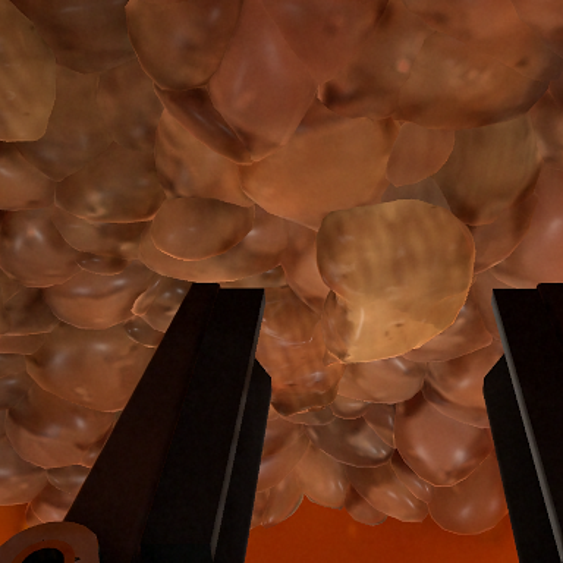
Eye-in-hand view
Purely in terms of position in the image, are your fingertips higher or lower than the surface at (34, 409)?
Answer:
Higher
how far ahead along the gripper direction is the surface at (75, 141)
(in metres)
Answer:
Approximately 0.045 m
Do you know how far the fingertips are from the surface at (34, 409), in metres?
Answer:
Approximately 0.140 m
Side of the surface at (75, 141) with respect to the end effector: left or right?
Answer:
Left
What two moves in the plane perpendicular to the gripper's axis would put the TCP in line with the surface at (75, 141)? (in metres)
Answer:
0.063 m left, 0.020 m up
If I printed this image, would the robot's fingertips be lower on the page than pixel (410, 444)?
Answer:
No
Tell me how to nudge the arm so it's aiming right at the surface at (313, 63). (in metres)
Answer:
0.010 m left, 0.045 m up
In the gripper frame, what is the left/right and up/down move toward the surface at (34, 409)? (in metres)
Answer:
0.099 m left, 0.071 m down
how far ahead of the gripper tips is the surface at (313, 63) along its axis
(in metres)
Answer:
Approximately 0.012 m
